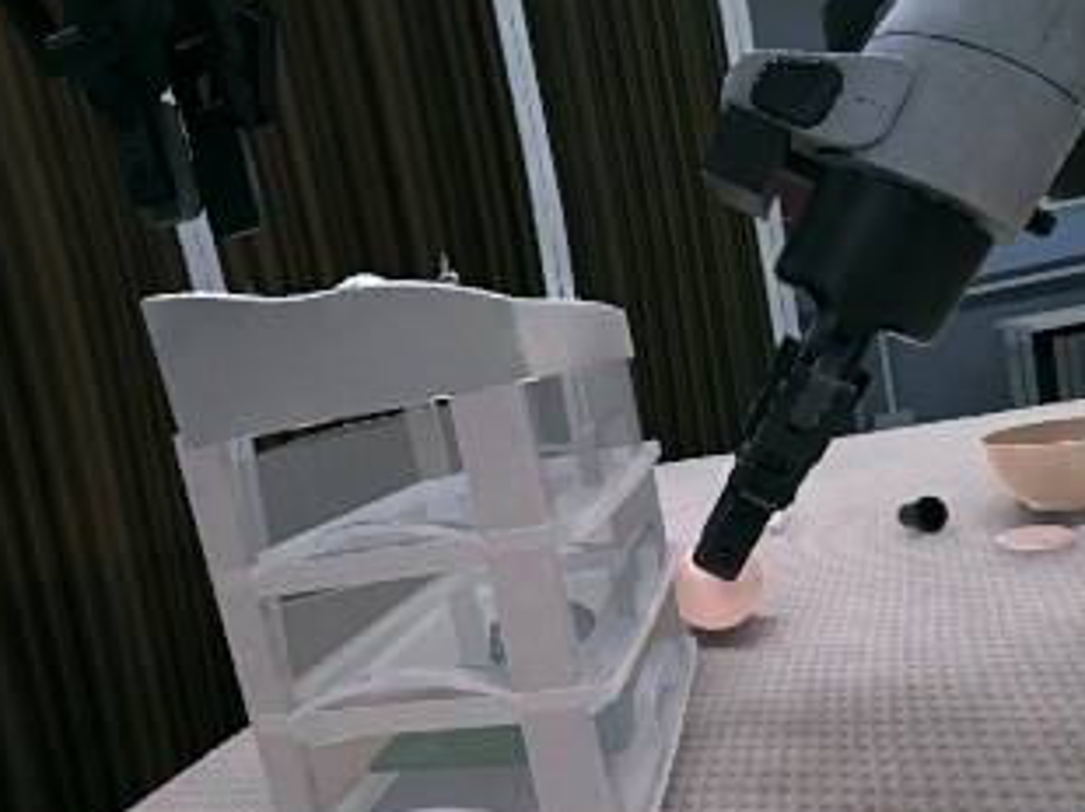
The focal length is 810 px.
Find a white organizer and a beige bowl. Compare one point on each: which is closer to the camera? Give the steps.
White organizer: pixel (428, 701), depth ≈ 31.1 cm
Beige bowl: pixel (1044, 467), depth ≈ 59.5 cm
Depths: 31.1 < 59.5
Closer: white organizer
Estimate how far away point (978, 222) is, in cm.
30.9
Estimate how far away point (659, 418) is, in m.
1.43
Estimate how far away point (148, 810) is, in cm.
43.8
